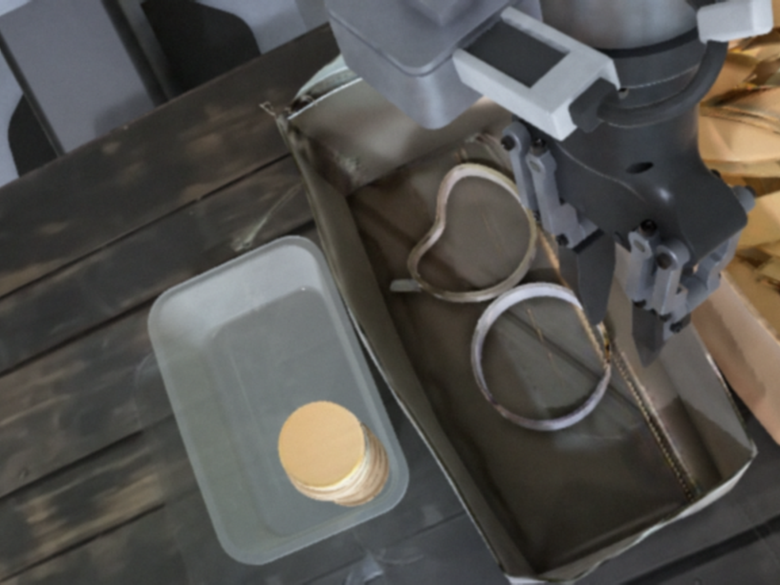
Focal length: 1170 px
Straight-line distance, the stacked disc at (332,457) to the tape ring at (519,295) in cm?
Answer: 16.5
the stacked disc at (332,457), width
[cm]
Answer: 4.7
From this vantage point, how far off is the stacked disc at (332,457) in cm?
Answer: 62.8
